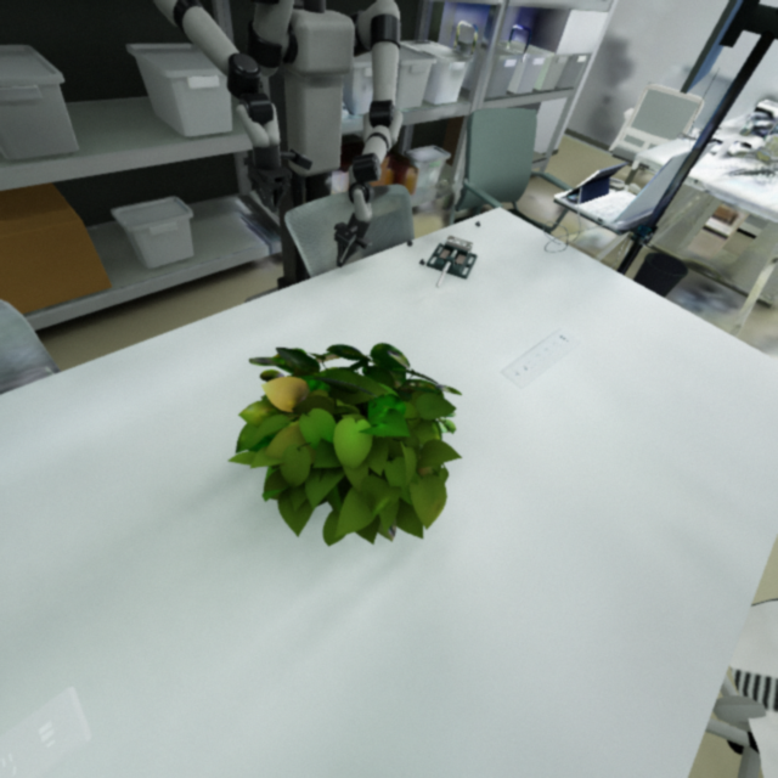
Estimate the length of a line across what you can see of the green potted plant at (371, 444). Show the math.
Actual span ≈ 29.3 cm
Edges: (237, 444), (449, 444)
Apparent span = 449 − 237 = 212 px
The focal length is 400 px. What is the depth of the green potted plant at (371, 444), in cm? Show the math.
Depth = focal length × actual span ÷ apparent span = 400 × 29.3 ÷ 212 = 55.3 cm
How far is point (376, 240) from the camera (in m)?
1.290
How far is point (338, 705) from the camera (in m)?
0.538
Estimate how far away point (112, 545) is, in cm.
62.7
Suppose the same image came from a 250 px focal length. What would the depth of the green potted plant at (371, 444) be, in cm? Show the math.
Depth = focal length × actual span ÷ apparent span = 250 × 29.3 ÷ 212 = 34.6 cm
